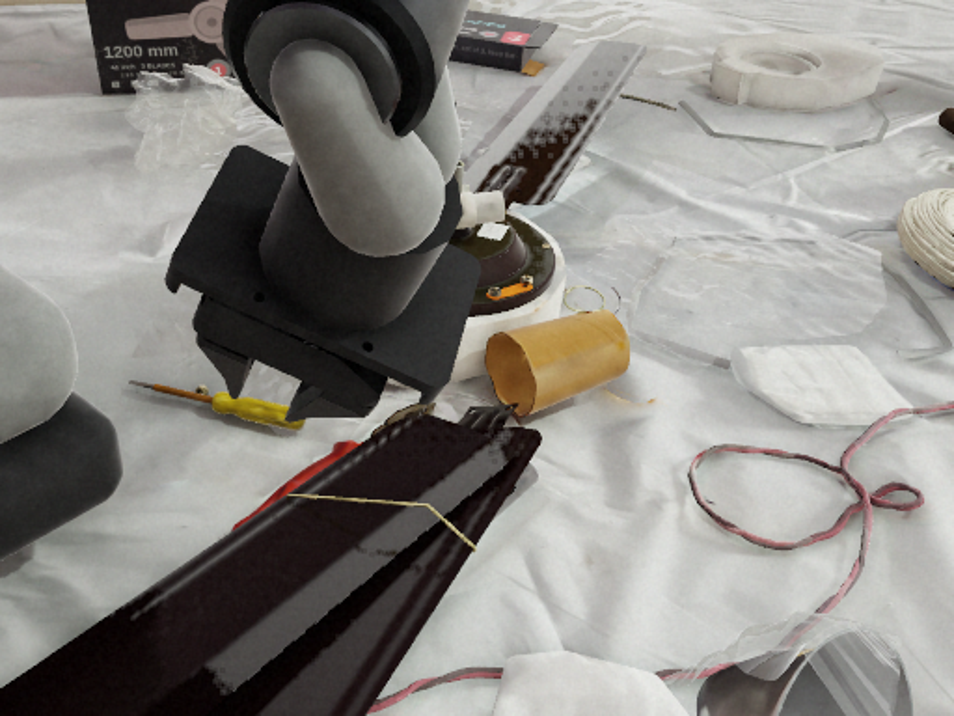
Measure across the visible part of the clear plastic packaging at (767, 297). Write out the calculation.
Physical span ≈ 25.5 cm
Edges: (622, 292), (884, 302)
Apparent span = sqrt((884 - 622)^2 + (302 - 292)^2) = 262 px
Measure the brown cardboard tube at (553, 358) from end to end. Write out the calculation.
Physical span ≈ 11.8 cm
Edges: (492, 381), (626, 333)
Apparent span = sqrt((626 - 492)^2 + (381 - 333)^2) = 142 px
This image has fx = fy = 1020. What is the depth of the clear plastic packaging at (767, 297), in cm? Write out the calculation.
Distance from the camera = focal length * physical span / apparent span = 1020 * 25.5 / 262 = 99.3 cm
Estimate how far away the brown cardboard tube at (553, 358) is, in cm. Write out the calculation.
Distance from the camera = focal length * physical span / apparent span = 1020 * 11.8 / 142 = 84.8 cm
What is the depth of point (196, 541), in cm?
68.5
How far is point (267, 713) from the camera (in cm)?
55.0
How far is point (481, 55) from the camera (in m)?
1.483
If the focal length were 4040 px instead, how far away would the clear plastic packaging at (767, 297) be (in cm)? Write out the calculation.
Distance from the camera = focal length * physical span / apparent span = 4040 * 25.5 / 262 = 393.2 cm
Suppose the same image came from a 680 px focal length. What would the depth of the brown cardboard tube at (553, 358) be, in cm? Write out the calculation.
Distance from the camera = focal length * physical span / apparent span = 680 * 11.8 / 142 = 56.5 cm
